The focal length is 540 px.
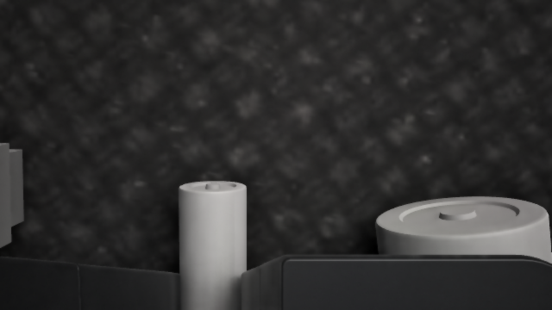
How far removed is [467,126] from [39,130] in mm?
98

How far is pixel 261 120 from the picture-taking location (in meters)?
0.123

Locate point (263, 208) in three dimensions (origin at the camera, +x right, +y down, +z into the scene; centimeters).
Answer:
(-0.3, 1.2, 12.5)

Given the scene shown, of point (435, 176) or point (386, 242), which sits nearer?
point (386, 242)

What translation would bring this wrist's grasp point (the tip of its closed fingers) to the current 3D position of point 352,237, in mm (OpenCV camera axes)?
(30, -12, 4)

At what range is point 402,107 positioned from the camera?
0.123 m

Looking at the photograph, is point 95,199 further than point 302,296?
Yes

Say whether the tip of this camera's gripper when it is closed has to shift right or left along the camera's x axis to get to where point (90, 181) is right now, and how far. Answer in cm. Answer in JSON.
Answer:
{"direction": "left", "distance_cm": 3.0}

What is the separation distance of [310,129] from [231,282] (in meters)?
0.038

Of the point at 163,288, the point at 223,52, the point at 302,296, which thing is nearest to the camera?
the point at 302,296

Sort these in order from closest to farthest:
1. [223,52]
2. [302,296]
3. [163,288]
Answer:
[302,296] → [163,288] → [223,52]

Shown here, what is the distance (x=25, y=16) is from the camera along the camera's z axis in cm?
12.1

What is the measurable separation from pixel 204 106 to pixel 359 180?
1.55 inches

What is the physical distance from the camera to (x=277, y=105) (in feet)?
0.404

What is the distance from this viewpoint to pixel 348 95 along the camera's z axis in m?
0.123

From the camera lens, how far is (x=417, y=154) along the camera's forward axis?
0.407ft

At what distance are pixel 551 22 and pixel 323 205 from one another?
0.066 m

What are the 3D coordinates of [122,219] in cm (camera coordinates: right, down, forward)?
(-3.6, 1.5, 12.5)

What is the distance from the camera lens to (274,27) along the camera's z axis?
12.1 centimetres

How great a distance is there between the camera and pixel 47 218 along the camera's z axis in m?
0.125

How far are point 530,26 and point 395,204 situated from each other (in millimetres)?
50

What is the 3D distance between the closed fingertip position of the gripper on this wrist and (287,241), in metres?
0.019

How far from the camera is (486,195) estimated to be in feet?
0.410

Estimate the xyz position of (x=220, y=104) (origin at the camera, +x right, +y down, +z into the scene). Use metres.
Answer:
(-0.013, -0.011, 0.123)

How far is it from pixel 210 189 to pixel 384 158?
41 millimetres
